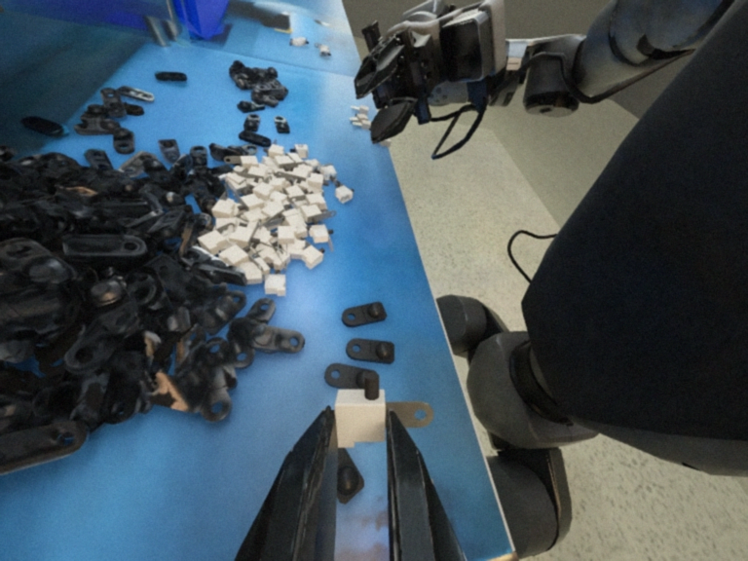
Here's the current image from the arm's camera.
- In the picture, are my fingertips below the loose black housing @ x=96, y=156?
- yes
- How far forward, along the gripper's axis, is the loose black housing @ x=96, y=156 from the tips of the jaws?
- 27.0 cm
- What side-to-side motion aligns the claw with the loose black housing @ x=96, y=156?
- left by 30.3 cm
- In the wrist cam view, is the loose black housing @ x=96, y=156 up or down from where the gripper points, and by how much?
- up by 6.3 cm
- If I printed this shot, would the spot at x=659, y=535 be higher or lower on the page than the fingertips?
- lower
